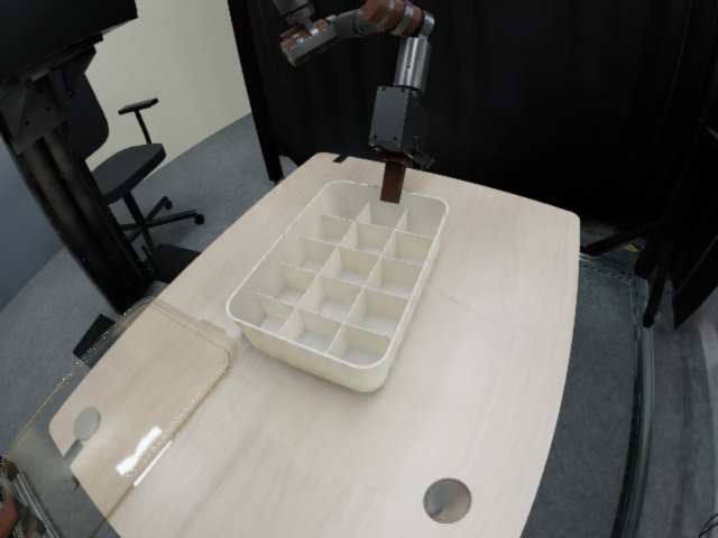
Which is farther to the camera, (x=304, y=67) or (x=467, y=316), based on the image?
(x=304, y=67)

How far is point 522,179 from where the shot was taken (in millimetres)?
1465

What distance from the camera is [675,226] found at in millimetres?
904

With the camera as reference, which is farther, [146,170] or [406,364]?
[146,170]

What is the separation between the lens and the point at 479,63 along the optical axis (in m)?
1.171

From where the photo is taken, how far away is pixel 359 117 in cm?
163.6

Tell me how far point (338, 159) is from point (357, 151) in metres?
1.121

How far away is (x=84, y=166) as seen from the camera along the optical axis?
55.5 cm

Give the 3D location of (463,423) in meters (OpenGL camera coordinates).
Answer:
(0.115, -0.169, -0.338)

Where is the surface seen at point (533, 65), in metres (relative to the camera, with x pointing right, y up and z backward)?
(0.693, 0.809, -1.073)

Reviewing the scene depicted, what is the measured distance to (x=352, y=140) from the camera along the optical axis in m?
1.760

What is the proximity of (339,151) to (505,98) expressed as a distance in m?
0.959

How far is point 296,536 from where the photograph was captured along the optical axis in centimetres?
26.5

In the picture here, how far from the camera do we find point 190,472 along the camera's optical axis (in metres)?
0.311

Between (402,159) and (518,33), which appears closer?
(402,159)

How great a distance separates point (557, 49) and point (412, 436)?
4.640 feet

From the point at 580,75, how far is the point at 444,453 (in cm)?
141.3

